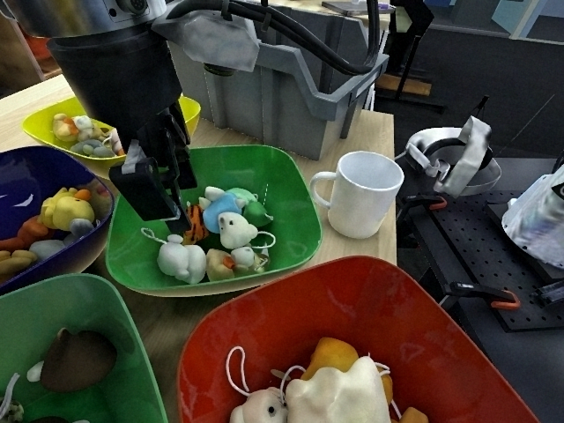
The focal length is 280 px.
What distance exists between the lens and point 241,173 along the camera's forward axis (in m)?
0.378

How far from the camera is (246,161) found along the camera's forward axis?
37.3 cm

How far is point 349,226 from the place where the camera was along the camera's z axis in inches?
14.07

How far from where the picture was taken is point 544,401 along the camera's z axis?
0.346 meters

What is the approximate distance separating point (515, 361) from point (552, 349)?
6.6 centimetres

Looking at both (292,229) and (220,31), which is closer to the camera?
(220,31)

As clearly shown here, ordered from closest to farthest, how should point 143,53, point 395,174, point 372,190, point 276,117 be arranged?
point 143,53, point 372,190, point 395,174, point 276,117

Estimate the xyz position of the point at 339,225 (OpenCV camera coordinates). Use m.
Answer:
(0.076, 0.018, 0.366)

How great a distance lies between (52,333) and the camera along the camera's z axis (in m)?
0.228

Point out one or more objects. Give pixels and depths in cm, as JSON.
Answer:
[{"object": "white mug", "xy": [355, 178], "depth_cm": 38.8}, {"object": "yellow plush chick", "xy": [76, 206], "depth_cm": 29.7}, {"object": "headset", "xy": [453, 149], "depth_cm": 65.2}, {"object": "dark brown plush toy", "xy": [68, 359], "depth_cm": 20.5}, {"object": "plush animal", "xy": [80, 132], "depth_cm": 40.9}, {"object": "white plush toy", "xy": [187, 270], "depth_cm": 29.6}]

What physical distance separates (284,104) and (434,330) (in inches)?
14.55

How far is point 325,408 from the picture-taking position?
6.97 inches

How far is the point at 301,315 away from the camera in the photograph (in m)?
0.253

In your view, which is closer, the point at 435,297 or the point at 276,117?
the point at 276,117

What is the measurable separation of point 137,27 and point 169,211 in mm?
128

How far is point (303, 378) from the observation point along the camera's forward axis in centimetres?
21.8

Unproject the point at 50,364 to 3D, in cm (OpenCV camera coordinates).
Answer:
(-16.8, 11.1, 20.3)

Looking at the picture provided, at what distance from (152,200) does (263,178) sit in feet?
0.603
